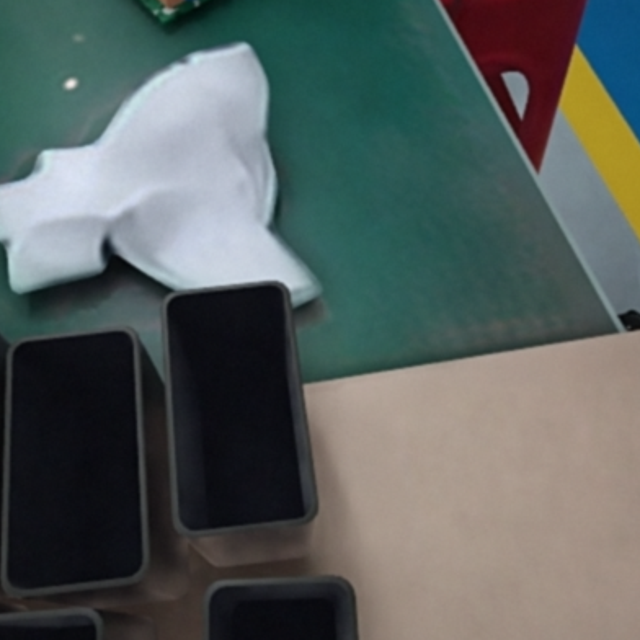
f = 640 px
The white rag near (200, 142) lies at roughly 8 inches from the camera.
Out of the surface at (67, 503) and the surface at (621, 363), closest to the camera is the surface at (67, 503).
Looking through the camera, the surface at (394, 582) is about 6 inches away.
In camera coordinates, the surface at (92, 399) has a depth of 7 inches.
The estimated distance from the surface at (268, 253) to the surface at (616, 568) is 5 inches.
